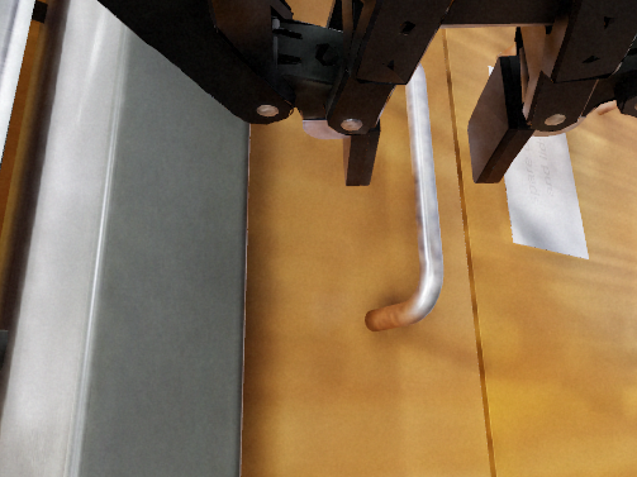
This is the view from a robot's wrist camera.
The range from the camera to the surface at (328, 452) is 17 centimeters.
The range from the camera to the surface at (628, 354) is 28 centimeters.
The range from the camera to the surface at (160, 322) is 13 centimeters.
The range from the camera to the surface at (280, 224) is 18 centimeters.
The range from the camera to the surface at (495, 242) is 25 centimeters.
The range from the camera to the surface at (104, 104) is 14 centimeters.
